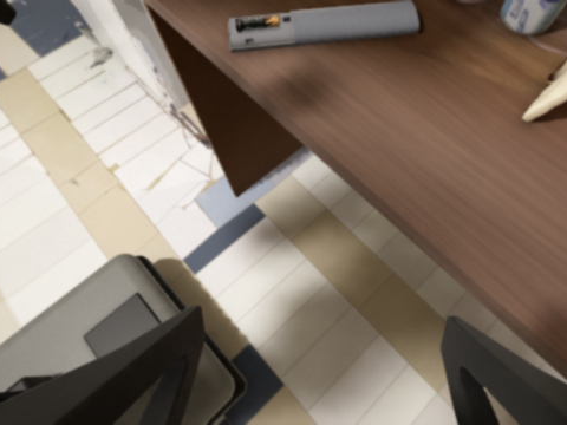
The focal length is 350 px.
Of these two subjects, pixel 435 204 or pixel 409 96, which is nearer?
pixel 435 204

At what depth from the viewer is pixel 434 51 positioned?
35.8 centimetres

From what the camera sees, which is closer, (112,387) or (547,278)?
(112,387)

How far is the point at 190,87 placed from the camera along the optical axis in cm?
73.6

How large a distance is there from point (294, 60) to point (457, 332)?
1.102 ft

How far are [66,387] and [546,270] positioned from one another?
1.029 feet

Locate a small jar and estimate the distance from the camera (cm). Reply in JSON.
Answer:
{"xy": [536, 21], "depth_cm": 33.9}

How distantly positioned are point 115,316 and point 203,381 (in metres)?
0.266

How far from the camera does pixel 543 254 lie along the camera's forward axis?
0.860ft

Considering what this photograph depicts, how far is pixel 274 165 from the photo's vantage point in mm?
1217

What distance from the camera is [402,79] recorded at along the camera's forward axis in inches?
13.59

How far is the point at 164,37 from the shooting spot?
62.2 cm

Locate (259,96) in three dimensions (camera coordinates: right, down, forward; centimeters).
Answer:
(-2.3, -12.1, 36.1)

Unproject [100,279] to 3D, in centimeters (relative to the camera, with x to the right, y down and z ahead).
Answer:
(-45.1, 16.6, 91.2)

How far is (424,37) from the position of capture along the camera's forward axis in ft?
1.203

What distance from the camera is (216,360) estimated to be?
2.748 feet

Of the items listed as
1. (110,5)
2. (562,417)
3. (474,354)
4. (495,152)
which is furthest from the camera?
(110,5)

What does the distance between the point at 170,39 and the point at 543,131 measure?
0.596 meters
